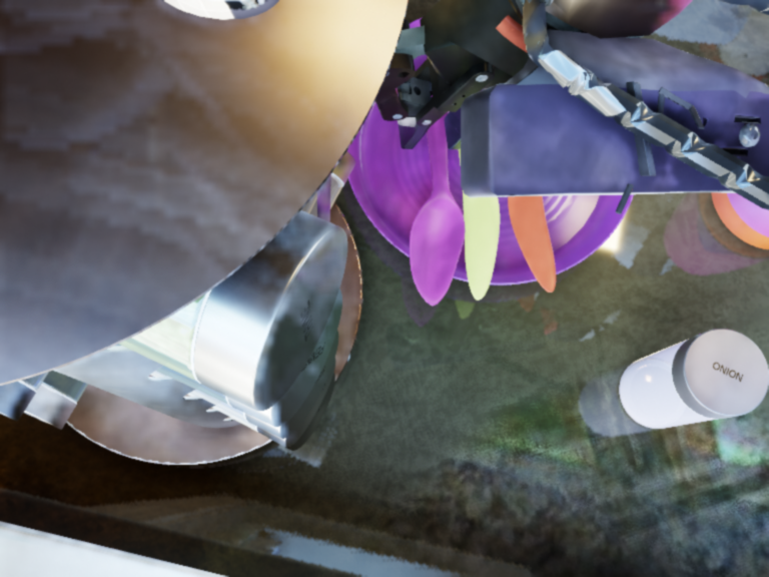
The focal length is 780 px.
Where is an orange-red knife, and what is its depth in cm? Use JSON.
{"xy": [533, 226], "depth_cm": 46.9}
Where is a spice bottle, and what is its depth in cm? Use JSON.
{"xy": [651, 389], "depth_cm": 42.1}
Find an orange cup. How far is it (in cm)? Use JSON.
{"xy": [725, 215], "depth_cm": 49.6}
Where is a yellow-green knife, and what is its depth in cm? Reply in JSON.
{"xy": [476, 235], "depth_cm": 46.5}
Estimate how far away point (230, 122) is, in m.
0.133
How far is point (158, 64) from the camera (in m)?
0.132
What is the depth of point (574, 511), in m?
0.452
